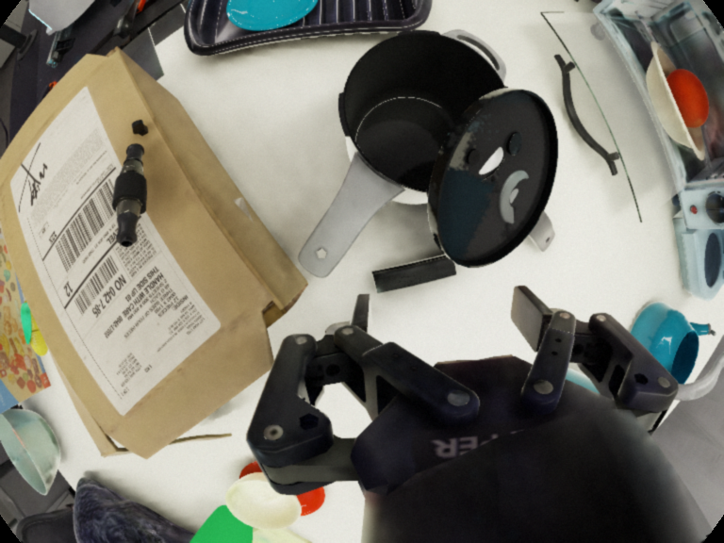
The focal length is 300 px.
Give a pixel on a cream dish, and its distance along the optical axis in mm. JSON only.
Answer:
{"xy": [657, 105], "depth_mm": 179}

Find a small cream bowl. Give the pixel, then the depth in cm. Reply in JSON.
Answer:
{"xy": [248, 500], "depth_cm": 25.7}

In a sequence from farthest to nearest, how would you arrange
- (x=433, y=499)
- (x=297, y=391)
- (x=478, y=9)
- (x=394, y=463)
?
1. (x=478, y=9)
2. (x=297, y=391)
3. (x=394, y=463)
4. (x=433, y=499)

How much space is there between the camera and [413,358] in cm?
9.1

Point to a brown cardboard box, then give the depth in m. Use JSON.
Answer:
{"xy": [148, 363], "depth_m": 0.132}

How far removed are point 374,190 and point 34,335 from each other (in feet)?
1.507

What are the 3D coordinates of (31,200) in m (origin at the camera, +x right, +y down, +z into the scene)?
(-0.231, -0.050, 0.113)

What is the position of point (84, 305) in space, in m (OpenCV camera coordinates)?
(-0.166, 0.021, 0.124)

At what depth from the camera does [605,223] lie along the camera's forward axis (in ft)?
0.838

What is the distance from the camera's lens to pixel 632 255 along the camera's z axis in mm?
260

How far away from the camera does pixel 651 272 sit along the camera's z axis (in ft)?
0.863

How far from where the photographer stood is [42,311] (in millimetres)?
118

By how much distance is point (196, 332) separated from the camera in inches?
5.40

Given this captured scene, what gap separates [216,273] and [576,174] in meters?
0.336

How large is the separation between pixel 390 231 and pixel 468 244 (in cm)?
7.8

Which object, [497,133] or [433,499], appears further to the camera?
[497,133]

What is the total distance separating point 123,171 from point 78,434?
18.69 inches

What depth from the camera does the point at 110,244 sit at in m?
0.127

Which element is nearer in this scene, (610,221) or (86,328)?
(86,328)

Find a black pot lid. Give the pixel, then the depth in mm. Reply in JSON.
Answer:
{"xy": [518, 134], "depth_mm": 158}

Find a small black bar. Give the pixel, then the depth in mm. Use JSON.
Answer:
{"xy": [390, 280], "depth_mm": 237}

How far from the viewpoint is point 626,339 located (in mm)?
85
